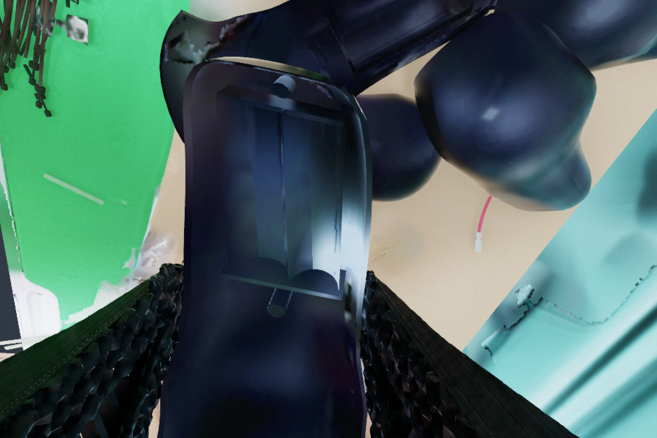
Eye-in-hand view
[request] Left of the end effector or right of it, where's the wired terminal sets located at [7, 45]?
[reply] left
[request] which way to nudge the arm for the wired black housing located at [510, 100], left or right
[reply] right
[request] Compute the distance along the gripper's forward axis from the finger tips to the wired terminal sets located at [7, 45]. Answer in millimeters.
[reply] approximately 117 mm
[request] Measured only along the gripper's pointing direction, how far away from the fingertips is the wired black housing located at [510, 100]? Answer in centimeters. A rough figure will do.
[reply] approximately 5 cm
